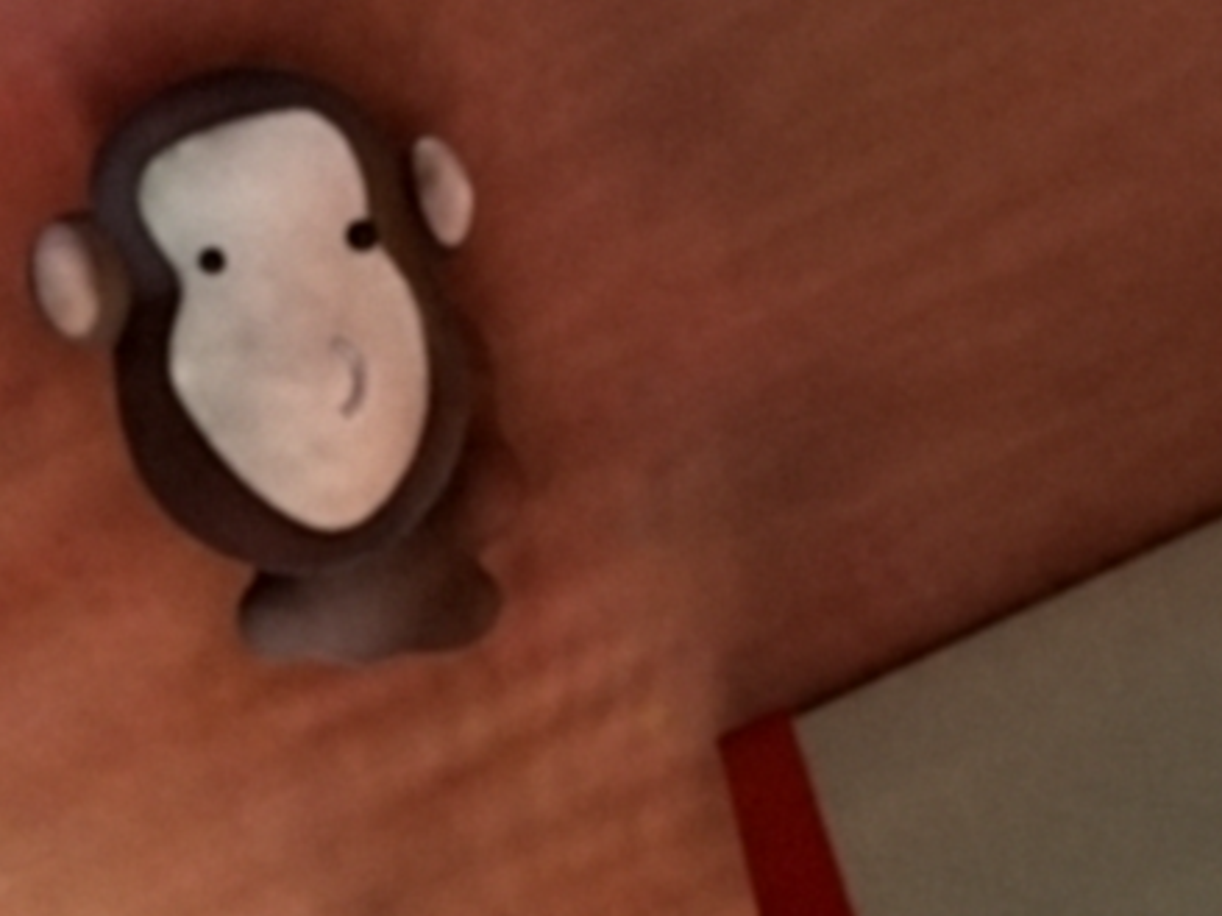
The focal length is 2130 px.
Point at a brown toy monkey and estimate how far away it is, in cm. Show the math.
Position in the image: (232, 293)
Edges: (158, 89), (489, 634)
Size in the image = √((489 - 158)² + (634 - 89)²) = 638 px
True size ≈ 6.2 cm
Distance from the camera = focal length × true size / size in the image = 2130 × 6.2 / 638 = 20.7 cm
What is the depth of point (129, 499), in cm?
23.2
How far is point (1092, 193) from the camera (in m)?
0.221
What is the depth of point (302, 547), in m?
0.200
